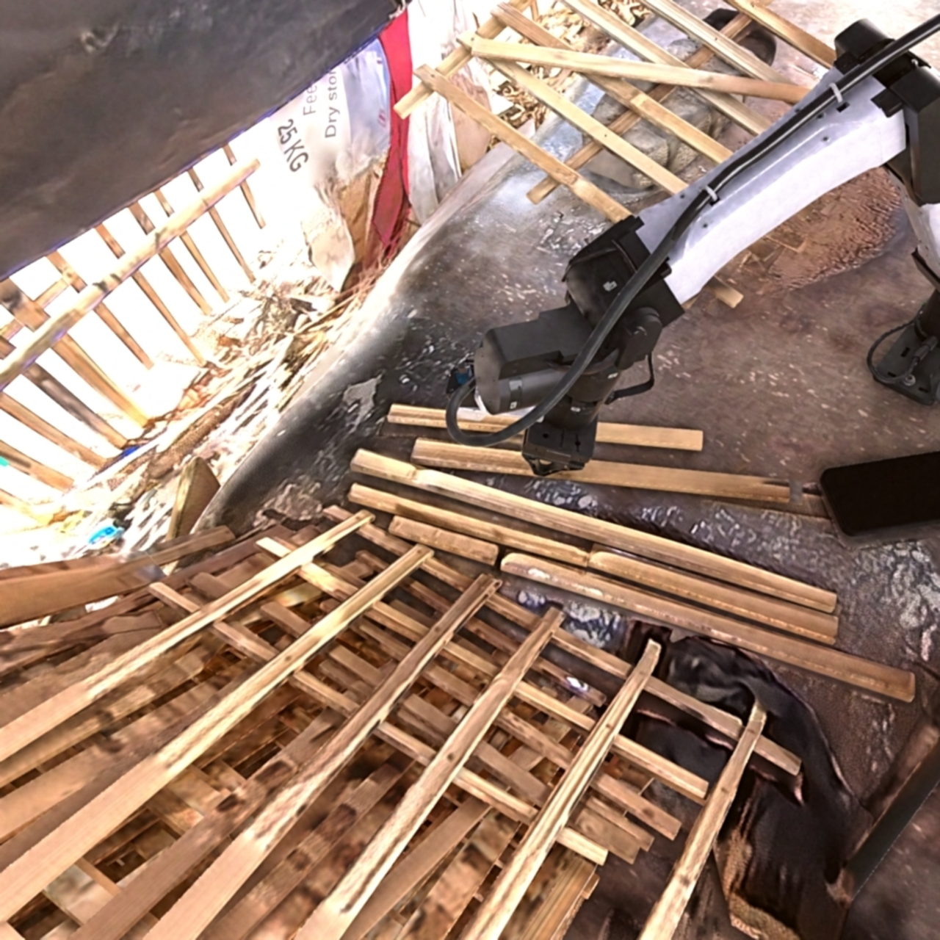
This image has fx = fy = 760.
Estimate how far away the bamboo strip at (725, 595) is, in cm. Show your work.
True span ≈ 24.3 cm
Edge pixels: (590, 552), (837, 632)
Span in the image = √((837 - 590)² + (632 - 552)²) = 260 px
Distance from the camera = focal length × true span / span in the image = 760 × 24.3 / 260 = 71.0 cm
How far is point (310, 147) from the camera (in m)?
1.489
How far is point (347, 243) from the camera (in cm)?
167.7
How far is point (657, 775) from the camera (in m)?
0.634
